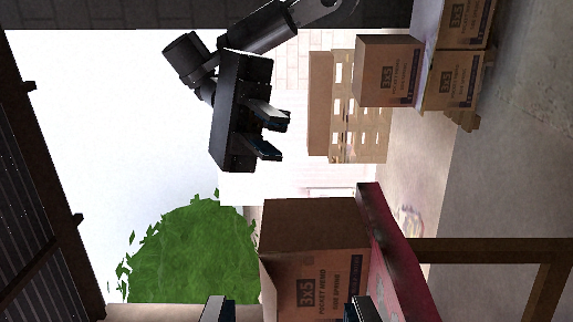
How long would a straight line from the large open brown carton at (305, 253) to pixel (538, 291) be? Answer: ~0.839 m
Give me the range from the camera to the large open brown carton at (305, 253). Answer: ~1.026 m
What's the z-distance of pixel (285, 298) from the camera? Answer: ~1.090 m
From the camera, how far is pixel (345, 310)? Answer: ~0.123 m
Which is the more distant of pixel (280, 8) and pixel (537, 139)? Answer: pixel (537, 139)
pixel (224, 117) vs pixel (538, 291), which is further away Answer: pixel (538, 291)
